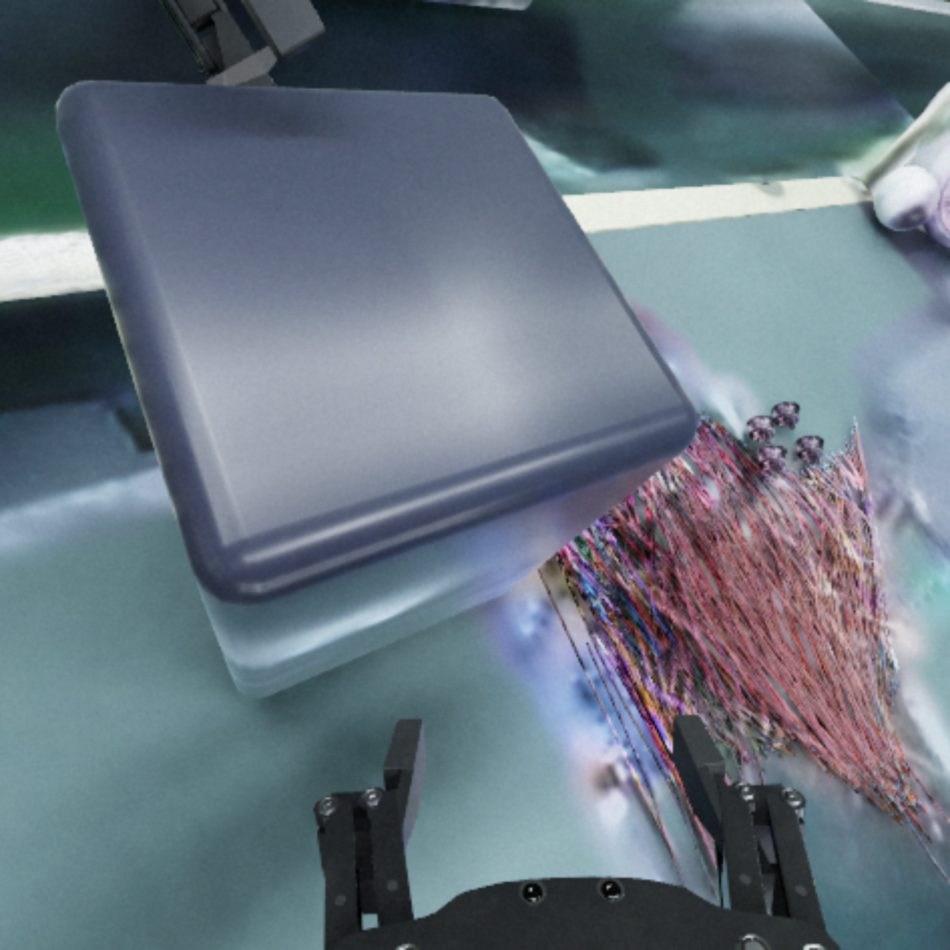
How far is the dark rounded box near x=336, y=470 from me, looking through this camera?
Options: 13.3 centimeters | 21.9 centimeters
Answer: 13.3 centimeters
Can you estimate how long the dark rounded box near x=336, y=470 is?
Options: 32.2 centimeters | 20.1 centimeters
Answer: 20.1 centimeters
